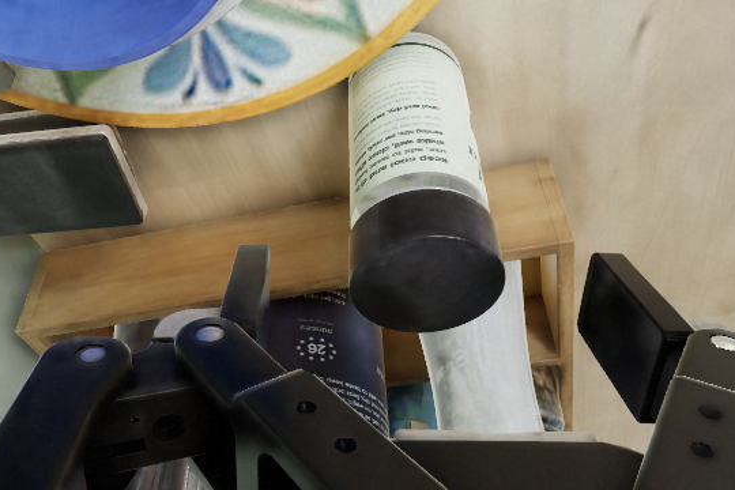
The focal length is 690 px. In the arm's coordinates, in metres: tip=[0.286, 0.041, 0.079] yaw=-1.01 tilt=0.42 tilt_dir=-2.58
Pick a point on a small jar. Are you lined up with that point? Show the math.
Small jar: at (423, 108)
Where the gripper would land: (392, 23)
Error right in the picture: about 0.011 m
Error up in the picture: about -0.011 m
Picture right, in the arm's axes = (cos(yaw), sin(yaw)) = (cos(-1.01), sin(-1.01)) = (0.532, -0.847)
Picture up, in the arm's axes = (-sin(yaw), cos(yaw)) = (0.847, 0.532)
Move = error right * picture right + error up * picture up = 0.011 * (0.532, -0.847) + (-0.011) * (0.847, 0.532) = (-0.003, -0.015) m
New position = tip + move = (0.286, 0.041) + (-0.003, -0.015) = (0.283, 0.026) m
Length of the move = sqrt((-0.003)^2 + (-0.015)^2) = 0.015 m
Lined up (within 0.02 m)? 0.015 < 0.02, so yes
